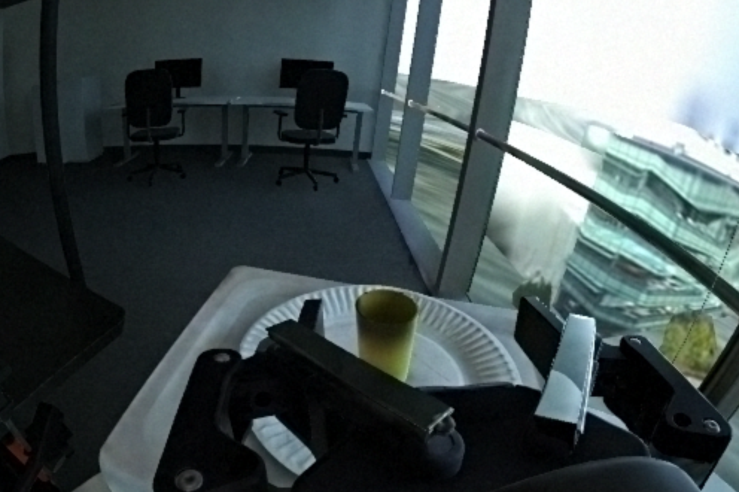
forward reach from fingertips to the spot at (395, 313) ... 10.1 centimetres
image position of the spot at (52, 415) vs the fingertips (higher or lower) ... lower
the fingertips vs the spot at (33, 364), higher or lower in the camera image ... higher
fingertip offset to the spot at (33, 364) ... 36.1 centimetres left, 11.0 centimetres down, 8.3 centimetres forward
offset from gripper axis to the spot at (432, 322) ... 4.2 centimetres right, 9.1 centimetres down
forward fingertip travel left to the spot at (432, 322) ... 15.9 centimetres
